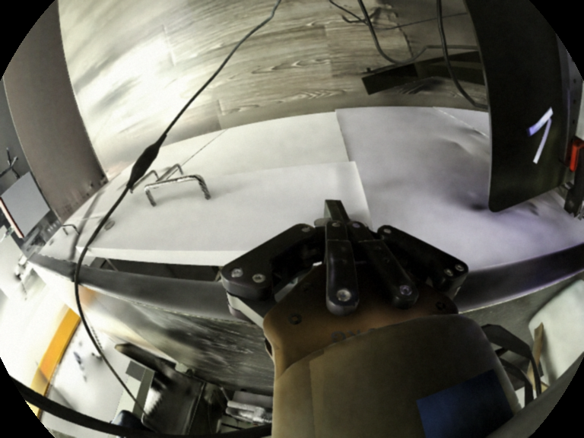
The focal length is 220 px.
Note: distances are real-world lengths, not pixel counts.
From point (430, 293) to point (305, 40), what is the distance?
90.5cm

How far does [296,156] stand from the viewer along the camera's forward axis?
1.387 ft

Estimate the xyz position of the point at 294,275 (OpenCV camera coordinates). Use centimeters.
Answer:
(0.2, 3.2, 12.3)

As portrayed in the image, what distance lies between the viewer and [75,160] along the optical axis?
43.27 inches

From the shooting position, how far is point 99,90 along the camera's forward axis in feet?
2.56

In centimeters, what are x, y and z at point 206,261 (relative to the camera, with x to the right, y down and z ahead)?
(-7.6, 3.8, 18.6)

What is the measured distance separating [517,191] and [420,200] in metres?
0.14

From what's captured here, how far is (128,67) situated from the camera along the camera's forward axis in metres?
0.72

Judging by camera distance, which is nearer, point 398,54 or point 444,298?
point 444,298

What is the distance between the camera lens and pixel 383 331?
0.138 ft

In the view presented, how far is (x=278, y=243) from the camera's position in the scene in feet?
0.36

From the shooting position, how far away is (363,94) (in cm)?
75.5

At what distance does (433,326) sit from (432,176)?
13.02 inches

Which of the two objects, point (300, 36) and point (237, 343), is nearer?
point (237, 343)

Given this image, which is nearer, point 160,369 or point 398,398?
point 398,398

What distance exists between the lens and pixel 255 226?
0.634ft

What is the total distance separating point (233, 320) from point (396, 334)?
5.69 inches
